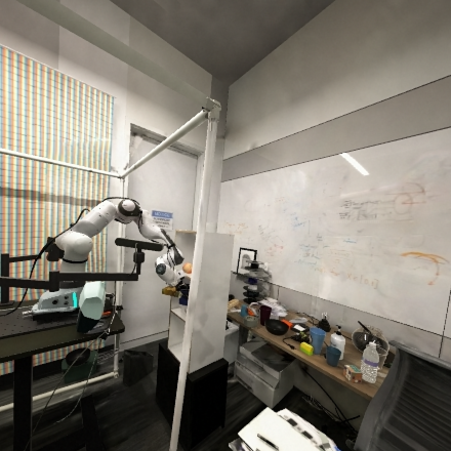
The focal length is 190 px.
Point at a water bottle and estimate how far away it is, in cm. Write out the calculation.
Position in the image: (371, 375)
Opposite edges: (367, 381), (372, 342)
Size in the image = sqrt((372 - 367)^2 + (381 - 342)^2) = 39 px
Physical size ≈ 19.5 cm
Depth = focal length * physical size / size in the image = 190 * 19.5 / 39 = 95.0 cm
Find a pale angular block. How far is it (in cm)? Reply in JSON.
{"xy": [86, 303], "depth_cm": 85.1}
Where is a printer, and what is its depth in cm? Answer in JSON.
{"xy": [270, 361], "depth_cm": 167.4}
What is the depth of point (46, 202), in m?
1.538
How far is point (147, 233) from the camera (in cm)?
117.8
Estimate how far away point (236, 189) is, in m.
2.469
